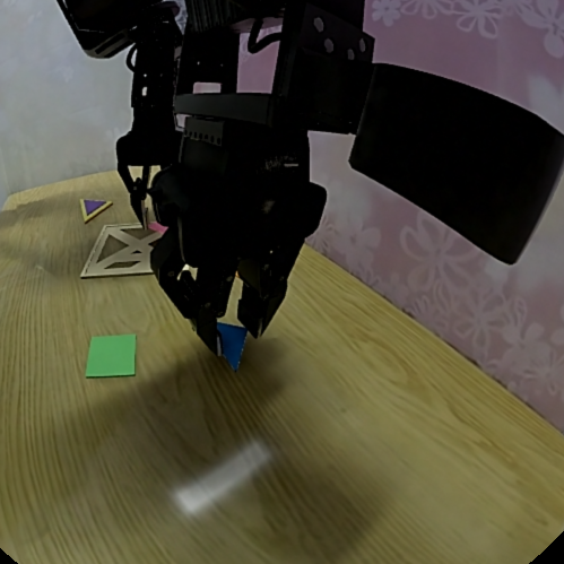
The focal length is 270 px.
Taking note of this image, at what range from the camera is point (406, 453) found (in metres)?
0.16

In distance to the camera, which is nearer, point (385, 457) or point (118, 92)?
point (385, 457)

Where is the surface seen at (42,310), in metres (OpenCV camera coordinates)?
(-0.246, 0.036, 0.206)

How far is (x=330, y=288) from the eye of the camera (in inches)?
12.23

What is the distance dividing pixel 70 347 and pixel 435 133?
0.27 meters

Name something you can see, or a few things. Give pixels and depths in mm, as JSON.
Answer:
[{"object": "green square", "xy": [116, 349], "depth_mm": 196}, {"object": "small blue triangle", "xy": [237, 338], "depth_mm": 204}, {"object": "tangram board", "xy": [93, 266], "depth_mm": 273}]

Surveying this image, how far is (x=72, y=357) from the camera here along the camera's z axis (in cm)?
17.9

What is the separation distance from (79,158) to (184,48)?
631 millimetres

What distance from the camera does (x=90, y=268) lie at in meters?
0.27

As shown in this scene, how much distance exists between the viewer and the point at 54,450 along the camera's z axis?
11.6 centimetres

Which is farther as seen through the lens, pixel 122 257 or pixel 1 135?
pixel 1 135

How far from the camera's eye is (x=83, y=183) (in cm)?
49.7

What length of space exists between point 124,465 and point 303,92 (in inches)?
8.38

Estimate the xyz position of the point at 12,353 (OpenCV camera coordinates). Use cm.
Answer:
(-24.2, 7.3, 15.8)

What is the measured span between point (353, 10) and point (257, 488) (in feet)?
0.80

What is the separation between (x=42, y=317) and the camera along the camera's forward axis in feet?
0.66

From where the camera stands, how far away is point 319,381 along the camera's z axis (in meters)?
0.21

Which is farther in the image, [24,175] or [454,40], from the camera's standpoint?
[24,175]
